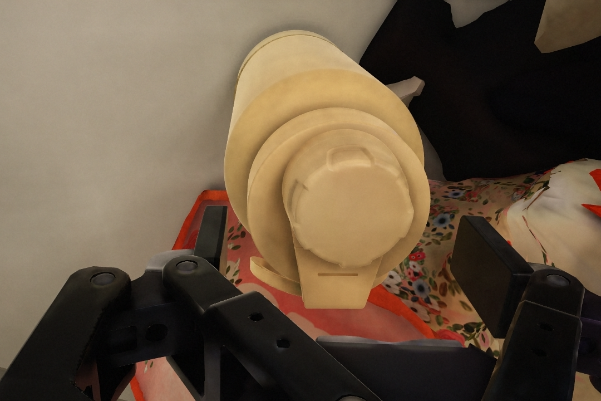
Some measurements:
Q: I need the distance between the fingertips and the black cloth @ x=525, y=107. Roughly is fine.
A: 0.23 m from the fingertips.
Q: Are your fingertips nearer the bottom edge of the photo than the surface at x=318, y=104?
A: Yes.
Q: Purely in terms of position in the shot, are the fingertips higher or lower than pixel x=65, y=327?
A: In the shot, the fingertips appear higher than pixel x=65, y=327.
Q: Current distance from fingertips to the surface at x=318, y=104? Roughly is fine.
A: That's about 0.05 m.
